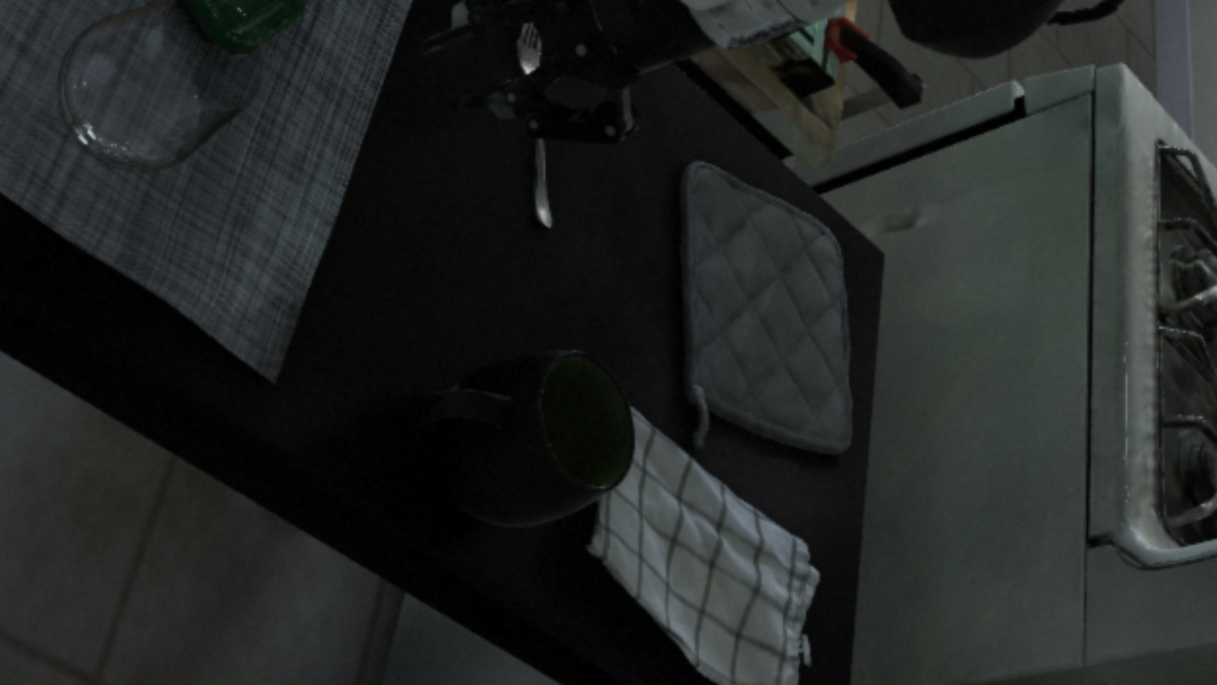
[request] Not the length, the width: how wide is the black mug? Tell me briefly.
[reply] About 0.13 meters across.
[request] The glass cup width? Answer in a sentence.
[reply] I'd say 0.11 meters.
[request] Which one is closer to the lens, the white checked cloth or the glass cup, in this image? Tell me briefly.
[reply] The glass cup, by the look of it.
